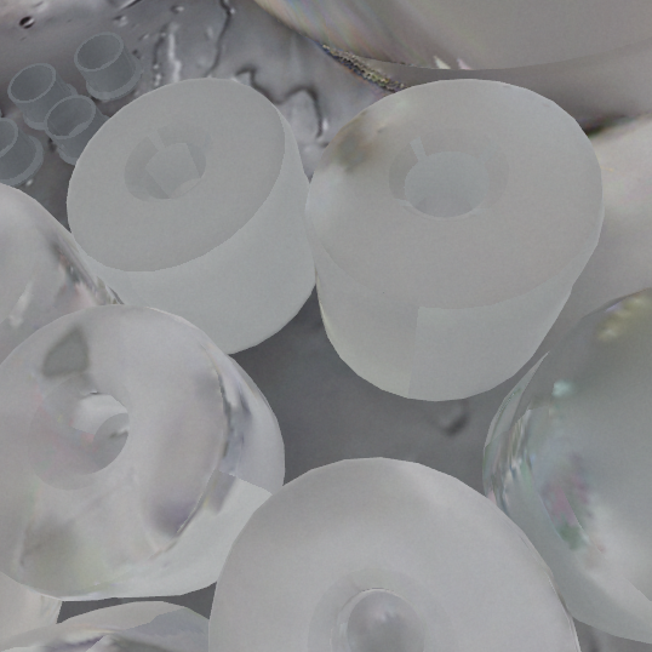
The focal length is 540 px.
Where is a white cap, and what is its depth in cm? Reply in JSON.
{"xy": [472, 233], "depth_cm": 9.5}
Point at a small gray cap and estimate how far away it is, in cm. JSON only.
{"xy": [1, 149], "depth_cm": 19.9}
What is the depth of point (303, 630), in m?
0.08
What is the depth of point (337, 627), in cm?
8.7
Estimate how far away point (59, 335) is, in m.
0.11
